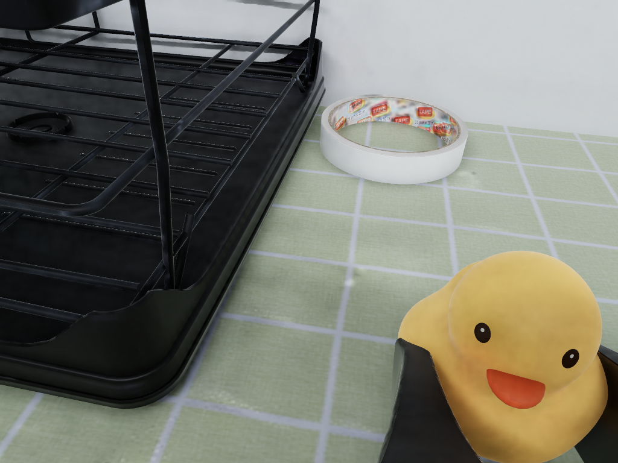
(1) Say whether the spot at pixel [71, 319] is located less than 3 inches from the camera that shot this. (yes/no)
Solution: No.
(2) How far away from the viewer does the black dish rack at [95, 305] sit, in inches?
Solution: Around 6.7 inches.
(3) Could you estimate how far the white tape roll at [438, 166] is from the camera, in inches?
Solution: Around 10.4 inches.
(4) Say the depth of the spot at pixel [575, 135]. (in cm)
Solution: Around 32.5 centimetres.
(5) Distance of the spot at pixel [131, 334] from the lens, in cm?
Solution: Around 13.4 centimetres.
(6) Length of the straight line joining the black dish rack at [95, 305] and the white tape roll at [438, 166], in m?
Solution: Around 0.189 metres.
